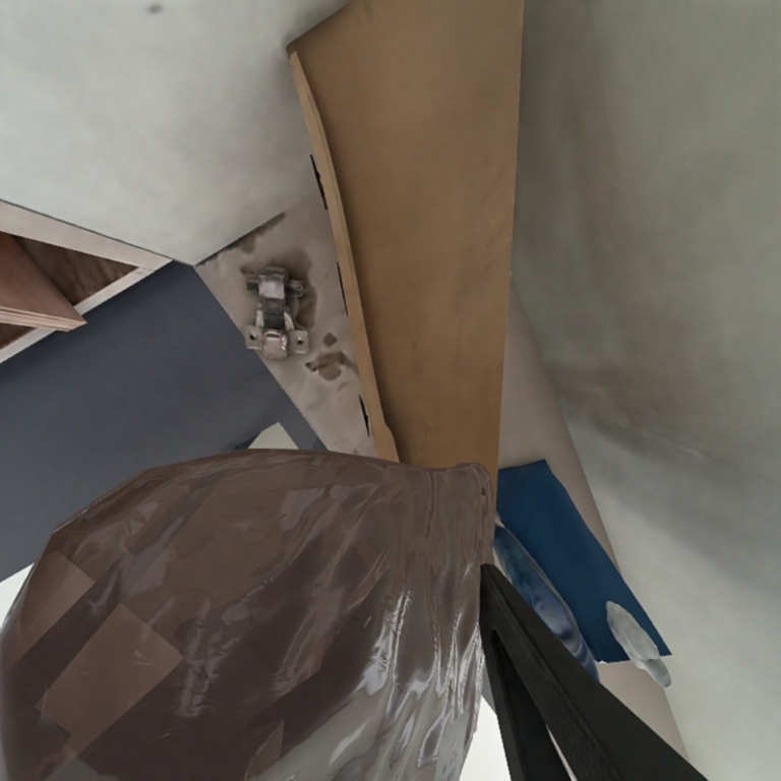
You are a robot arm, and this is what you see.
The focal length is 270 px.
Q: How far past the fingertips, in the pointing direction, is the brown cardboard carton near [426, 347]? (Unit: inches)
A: 3.8 inches from the fingertips.
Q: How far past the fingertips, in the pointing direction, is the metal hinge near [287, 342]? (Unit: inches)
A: 8.1 inches from the fingertips.
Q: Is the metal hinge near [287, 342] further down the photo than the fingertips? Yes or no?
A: No.
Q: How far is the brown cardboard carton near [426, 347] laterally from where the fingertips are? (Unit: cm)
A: Best guess: 2.5 centimetres right.
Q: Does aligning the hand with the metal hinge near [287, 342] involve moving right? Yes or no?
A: no
